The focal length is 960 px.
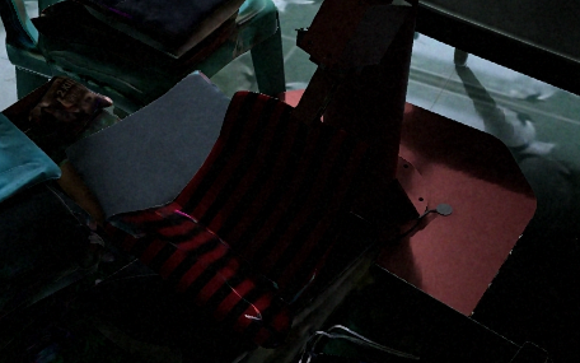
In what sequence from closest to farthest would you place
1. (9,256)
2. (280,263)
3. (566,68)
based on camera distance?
(9,256)
(280,263)
(566,68)

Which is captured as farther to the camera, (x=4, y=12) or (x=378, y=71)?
(x=4, y=12)

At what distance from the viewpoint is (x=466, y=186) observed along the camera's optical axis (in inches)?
67.79

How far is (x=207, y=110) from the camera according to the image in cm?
134.3

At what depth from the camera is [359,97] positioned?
4.818ft

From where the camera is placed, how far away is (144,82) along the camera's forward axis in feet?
5.340

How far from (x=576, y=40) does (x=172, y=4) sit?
0.717 m

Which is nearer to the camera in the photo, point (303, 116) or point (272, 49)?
point (303, 116)

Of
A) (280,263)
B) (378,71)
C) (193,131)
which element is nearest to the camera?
(280,263)

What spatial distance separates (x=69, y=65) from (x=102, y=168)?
1.502 feet

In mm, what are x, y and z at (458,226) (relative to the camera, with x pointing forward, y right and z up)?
(1651, 288, -76)

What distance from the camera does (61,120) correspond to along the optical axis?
53.78 inches

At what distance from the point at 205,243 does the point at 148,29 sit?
64.1 centimetres

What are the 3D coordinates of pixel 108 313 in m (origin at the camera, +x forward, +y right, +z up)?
(1.050, -0.199, -0.145)

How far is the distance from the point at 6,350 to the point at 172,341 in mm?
191

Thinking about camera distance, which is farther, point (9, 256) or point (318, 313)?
point (318, 313)

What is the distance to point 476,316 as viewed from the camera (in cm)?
160.1

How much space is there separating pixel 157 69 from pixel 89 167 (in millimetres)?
406

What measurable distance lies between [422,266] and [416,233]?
0.074 m

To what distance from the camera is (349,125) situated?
1.512 metres

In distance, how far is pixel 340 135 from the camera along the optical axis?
1046mm

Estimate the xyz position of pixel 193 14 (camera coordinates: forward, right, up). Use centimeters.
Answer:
(158.2, -15.7, 27.2)

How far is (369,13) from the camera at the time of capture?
0.943 m
